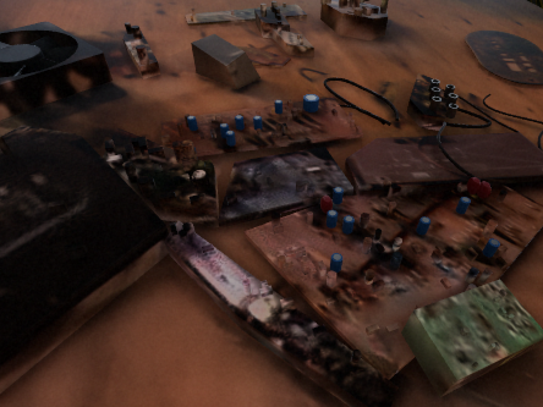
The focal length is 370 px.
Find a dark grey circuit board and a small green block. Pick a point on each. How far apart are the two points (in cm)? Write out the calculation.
Dark grey circuit board: pixel (291, 176), depth ≈ 26.3 cm
Small green block: pixel (450, 346), depth ≈ 16.4 cm
Gap across the image ≈ 12.0 cm
Depth gap = 26.3 - 16.4 = 9.9 cm
Distance = √(gap across the image² + depth gap²) = √(12.0² + 9.9²) = 15.6 cm
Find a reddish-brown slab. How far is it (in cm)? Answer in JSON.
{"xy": [411, 174], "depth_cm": 26.5}
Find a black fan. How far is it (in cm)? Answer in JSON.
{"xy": [42, 73], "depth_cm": 31.1}
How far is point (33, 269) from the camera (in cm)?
18.5
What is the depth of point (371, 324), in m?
0.19
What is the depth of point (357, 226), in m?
0.24
